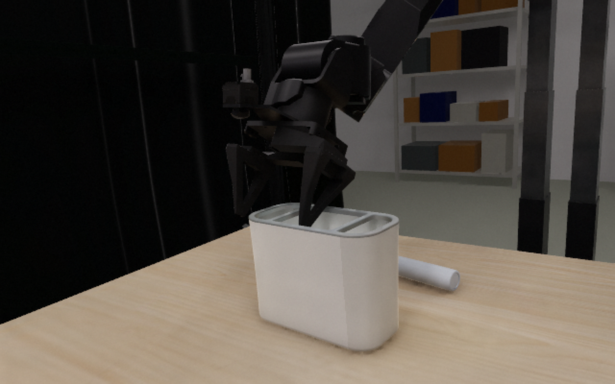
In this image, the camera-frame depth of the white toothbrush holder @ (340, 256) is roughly 41.5cm.
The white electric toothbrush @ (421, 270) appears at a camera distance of 56.5cm.
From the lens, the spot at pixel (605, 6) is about 88.7cm away.
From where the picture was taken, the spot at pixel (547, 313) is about 48.5cm away.
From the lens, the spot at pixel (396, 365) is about 41.0cm away.
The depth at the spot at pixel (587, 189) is 96.3cm.
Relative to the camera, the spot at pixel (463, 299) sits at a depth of 52.8cm.
